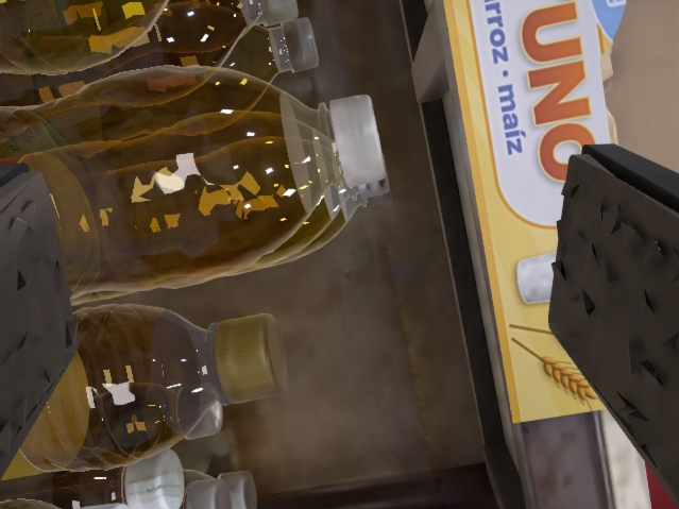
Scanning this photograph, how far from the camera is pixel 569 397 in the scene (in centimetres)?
19.2

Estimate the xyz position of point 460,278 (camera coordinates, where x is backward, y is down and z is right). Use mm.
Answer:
(-469, 18, 89)

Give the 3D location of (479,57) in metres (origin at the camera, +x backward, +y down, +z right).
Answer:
(-0.179, -0.055, 0.039)

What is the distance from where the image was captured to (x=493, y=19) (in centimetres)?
17.7

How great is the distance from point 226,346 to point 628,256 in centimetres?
17.3

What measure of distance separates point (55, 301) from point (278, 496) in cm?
49.2

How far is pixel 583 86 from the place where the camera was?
178 millimetres

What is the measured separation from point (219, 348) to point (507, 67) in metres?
0.130

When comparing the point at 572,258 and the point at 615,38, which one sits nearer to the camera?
the point at 572,258

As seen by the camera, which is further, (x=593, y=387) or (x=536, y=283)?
(x=536, y=283)

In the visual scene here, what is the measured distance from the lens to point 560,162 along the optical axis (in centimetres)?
18.2

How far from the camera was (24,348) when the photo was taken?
6.8 cm

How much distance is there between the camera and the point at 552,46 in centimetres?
17.7

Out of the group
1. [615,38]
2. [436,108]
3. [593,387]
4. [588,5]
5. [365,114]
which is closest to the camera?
[593,387]

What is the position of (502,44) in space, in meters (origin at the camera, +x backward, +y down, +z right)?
(-0.178, -0.059, 0.045)

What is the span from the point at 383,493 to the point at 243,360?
12.74 inches

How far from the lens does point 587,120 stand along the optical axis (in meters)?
0.179

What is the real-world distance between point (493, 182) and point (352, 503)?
37.7 centimetres

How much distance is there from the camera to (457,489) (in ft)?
1.579

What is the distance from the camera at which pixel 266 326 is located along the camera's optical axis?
0.224 meters

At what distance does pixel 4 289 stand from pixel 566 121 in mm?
157

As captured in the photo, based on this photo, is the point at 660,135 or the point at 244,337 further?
the point at 660,135

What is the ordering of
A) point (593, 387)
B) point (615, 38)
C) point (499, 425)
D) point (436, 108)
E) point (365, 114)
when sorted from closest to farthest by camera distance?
point (593, 387) → point (365, 114) → point (615, 38) → point (436, 108) → point (499, 425)
